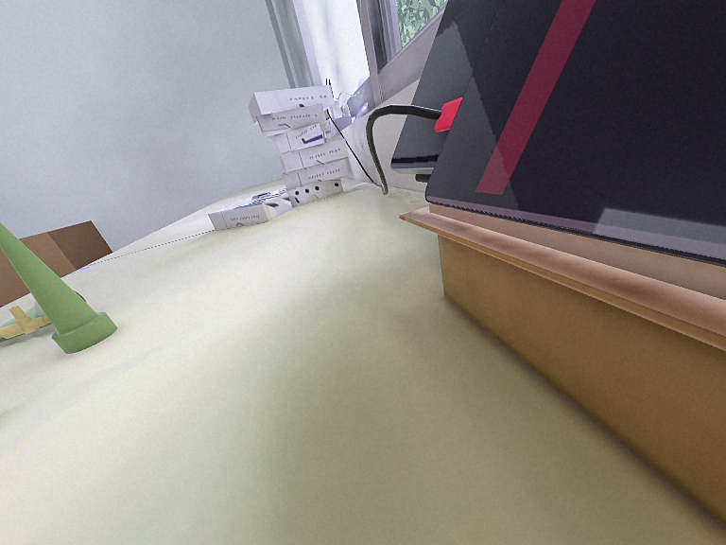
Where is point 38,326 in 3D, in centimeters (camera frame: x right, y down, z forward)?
(-21.5, 3.6, 17.0)

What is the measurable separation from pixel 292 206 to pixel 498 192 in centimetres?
52.7

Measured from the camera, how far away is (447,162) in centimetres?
9.9

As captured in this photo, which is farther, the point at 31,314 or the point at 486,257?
the point at 31,314

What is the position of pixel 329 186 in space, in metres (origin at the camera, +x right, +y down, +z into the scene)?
(-0.074, -0.189, 0.568)

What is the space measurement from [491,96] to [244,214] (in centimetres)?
47.7

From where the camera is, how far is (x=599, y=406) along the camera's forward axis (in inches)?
2.64

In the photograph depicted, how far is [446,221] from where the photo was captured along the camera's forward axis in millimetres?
94

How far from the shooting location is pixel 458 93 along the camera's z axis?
0.388 feet

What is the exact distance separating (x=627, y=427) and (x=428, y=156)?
0.121 meters

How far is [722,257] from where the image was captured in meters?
0.034

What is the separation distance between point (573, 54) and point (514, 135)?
0.019m

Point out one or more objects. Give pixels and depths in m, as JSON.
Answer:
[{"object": "green cone stake", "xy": [37, 277], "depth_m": 0.162}, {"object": "white box", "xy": [251, 211], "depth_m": 0.471}, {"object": "cardboard box", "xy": [563, 301], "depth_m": 0.067}]

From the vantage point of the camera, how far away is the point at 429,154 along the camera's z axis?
0.129m

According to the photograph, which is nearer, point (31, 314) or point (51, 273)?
point (51, 273)

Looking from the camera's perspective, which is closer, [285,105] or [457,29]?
[457,29]

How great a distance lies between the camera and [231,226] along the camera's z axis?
505 mm

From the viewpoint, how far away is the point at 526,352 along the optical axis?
8.8 centimetres
